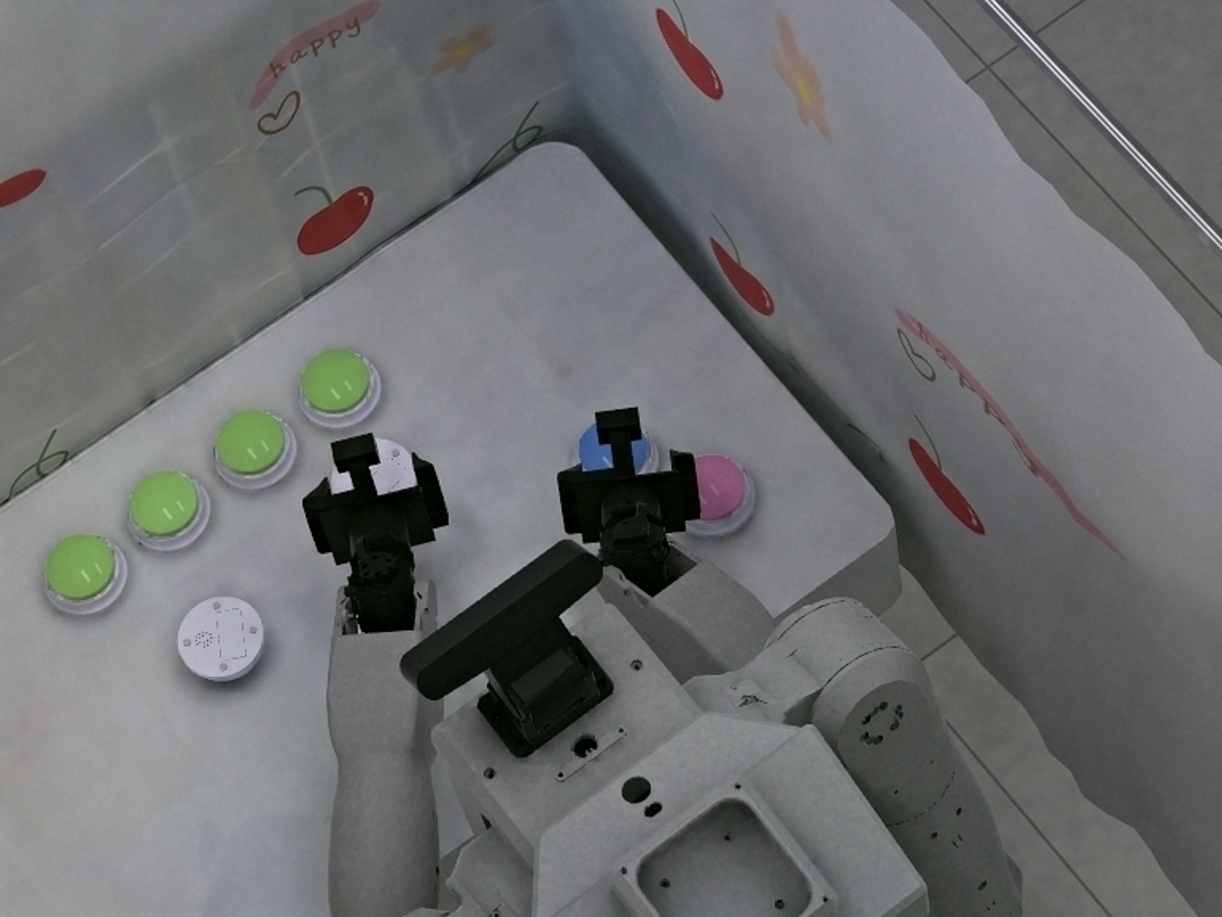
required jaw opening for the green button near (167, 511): 9 centimetres
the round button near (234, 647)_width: 9 centimetres
